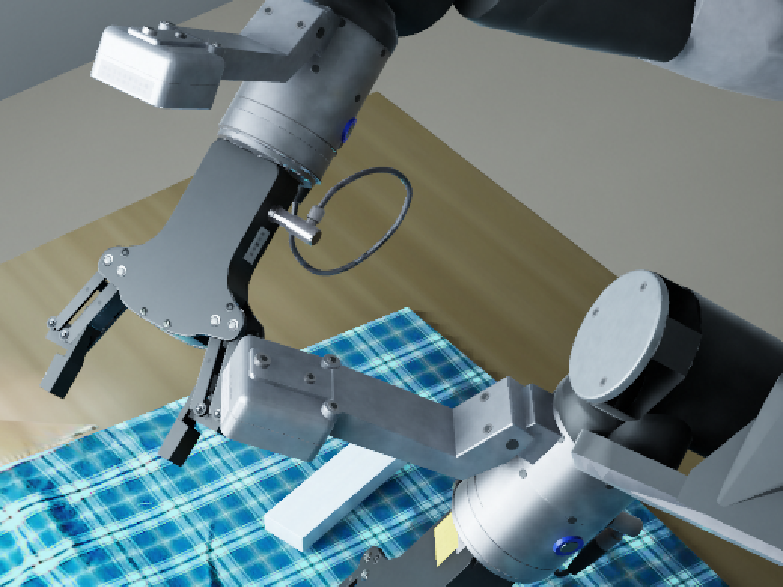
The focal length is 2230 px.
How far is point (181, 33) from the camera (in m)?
0.988
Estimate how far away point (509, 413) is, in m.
0.930
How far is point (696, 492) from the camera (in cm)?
88.0
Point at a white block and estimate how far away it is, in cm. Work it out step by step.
Position in the image: (292, 521)
Opposite edges: (315, 472), (349, 511)
Span in the image = √((349 - 315)² + (511 - 472)²) = 52 px
True span ≈ 2.9 cm
Distance = focal length × true span / span in the image = 2230 × 2.9 / 52 = 124.4 cm
